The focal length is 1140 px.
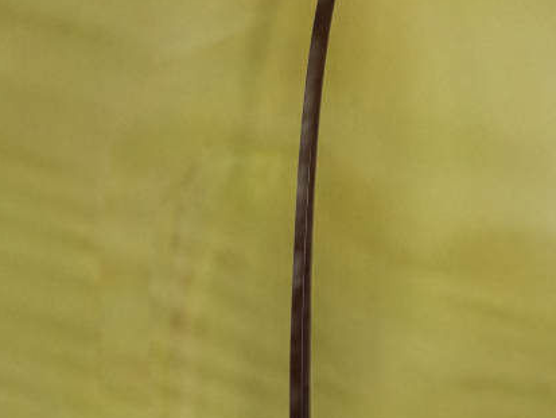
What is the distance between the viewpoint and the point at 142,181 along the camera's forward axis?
186mm

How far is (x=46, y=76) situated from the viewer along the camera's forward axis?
0.183 metres

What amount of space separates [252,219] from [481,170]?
3.8 cm

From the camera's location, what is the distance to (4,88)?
184mm

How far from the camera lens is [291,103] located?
0.593 ft

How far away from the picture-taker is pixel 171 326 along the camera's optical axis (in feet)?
0.631

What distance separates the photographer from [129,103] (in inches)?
7.21

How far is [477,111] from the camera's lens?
0.586 ft

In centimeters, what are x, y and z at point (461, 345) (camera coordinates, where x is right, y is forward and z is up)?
(3.1, 18.9, -2.3)

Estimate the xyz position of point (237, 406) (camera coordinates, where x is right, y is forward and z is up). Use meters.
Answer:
(-0.007, 0.195, -0.034)

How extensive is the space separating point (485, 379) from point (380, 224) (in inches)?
1.27

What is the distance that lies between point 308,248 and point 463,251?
4.7 centimetres

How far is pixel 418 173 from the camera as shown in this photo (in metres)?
0.182

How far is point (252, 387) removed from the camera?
0.636ft

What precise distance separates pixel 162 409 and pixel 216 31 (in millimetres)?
65

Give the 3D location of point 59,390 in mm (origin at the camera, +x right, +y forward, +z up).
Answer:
(-37, 197, -31)
